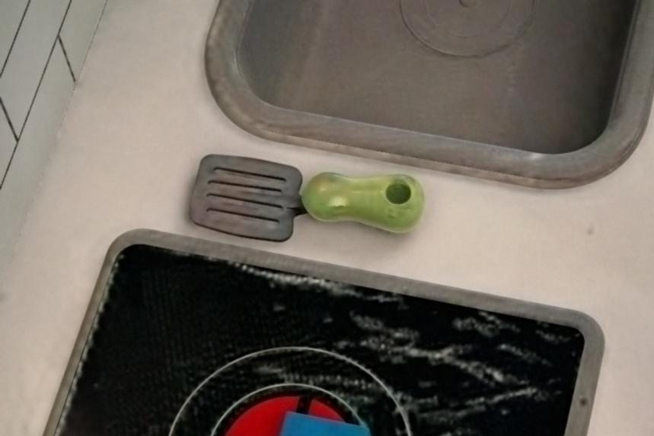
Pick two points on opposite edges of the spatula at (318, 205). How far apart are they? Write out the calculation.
Physical span: about 9.2 cm
Edges: (192, 192), (422, 216)
Apparent span = sqrt((422 - 192)^2 + (216 - 192)^2) = 231 px
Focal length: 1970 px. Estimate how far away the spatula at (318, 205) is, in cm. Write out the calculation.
Depth = focal length * physical span / apparent span = 1970 * 9.2 / 231 = 78.5 cm
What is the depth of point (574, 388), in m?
0.725
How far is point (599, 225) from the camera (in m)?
0.759
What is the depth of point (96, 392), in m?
0.734
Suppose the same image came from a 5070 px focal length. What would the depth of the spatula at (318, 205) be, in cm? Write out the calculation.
Depth = focal length * physical span / apparent span = 5070 * 9.2 / 231 = 201.9 cm
